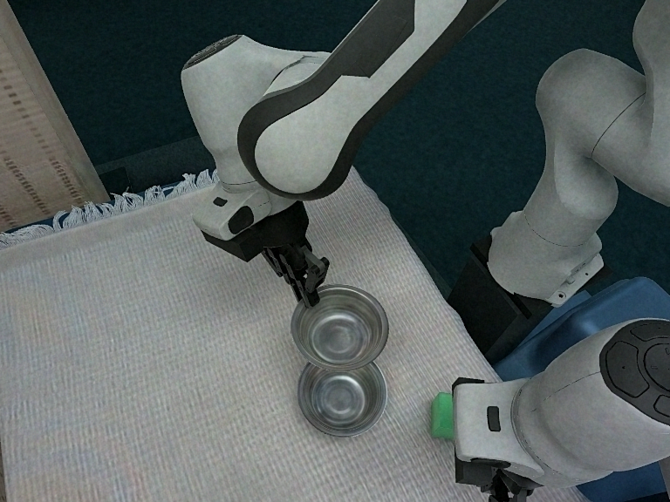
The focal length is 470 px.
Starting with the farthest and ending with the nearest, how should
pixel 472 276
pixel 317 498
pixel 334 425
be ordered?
1. pixel 472 276
2. pixel 334 425
3. pixel 317 498

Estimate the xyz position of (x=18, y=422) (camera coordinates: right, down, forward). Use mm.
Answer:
(-456, 247, 671)

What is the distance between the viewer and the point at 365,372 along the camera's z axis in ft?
2.36

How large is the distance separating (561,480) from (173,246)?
71.3 cm

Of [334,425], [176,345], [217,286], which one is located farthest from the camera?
[217,286]

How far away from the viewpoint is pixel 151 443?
0.67 metres

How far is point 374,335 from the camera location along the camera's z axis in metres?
0.65

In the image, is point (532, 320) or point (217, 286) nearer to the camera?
point (217, 286)

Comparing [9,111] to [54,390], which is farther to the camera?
[9,111]

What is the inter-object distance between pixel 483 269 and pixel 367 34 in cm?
63.3

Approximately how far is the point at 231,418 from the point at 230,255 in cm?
29.5

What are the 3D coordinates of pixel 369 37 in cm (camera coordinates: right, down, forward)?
(2.5, -15.3, 33.5)

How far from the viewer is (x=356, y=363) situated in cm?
59.9

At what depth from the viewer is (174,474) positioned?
0.65 meters

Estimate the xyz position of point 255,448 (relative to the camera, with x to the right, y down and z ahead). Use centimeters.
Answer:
(-11.5, 28.5, 67.1)

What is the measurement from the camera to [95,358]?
0.73 metres

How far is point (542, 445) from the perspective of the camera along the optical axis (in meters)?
0.36

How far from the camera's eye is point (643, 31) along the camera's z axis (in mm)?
487

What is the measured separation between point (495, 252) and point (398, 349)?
0.853ft

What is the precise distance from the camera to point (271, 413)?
2.299 feet

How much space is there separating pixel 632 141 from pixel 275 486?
0.64 metres

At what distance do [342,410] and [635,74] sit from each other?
0.60m

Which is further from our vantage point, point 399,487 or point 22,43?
point 22,43
